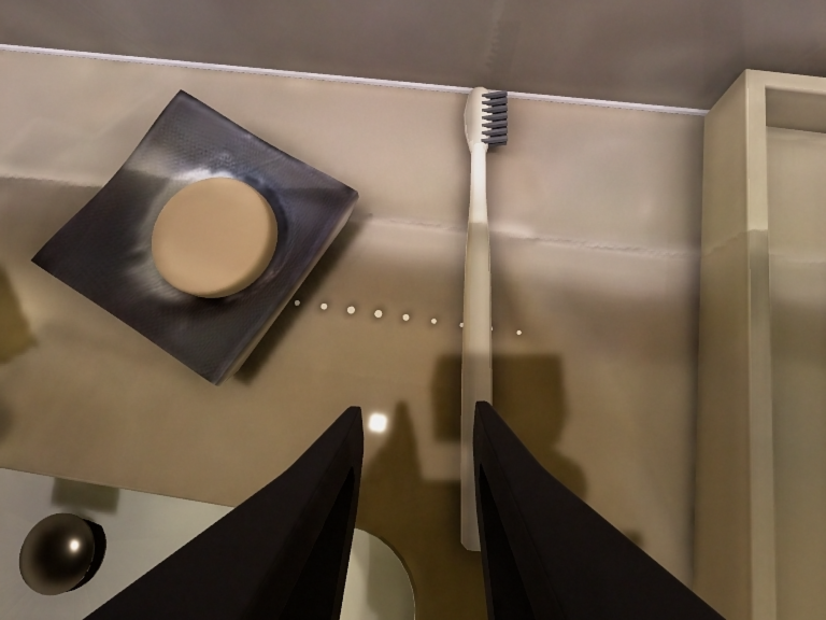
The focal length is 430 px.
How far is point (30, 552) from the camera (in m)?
0.286
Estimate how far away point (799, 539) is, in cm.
14.4
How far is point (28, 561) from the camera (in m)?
0.285
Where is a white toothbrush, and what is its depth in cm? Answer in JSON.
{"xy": [478, 329], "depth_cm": 16.4}
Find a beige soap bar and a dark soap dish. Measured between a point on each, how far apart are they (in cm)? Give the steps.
Beige soap bar: pixel (219, 220), depth ≈ 16.3 cm
Dark soap dish: pixel (119, 236), depth ≈ 17.0 cm
Gap in the image plane ≈ 4.3 cm
Depth gap = 17.0 - 16.3 = 0.7 cm
Total distance = sqrt(gap in the image plane^2 + depth gap^2) = sqrt(4.3^2 + 0.7^2) = 4.4 cm
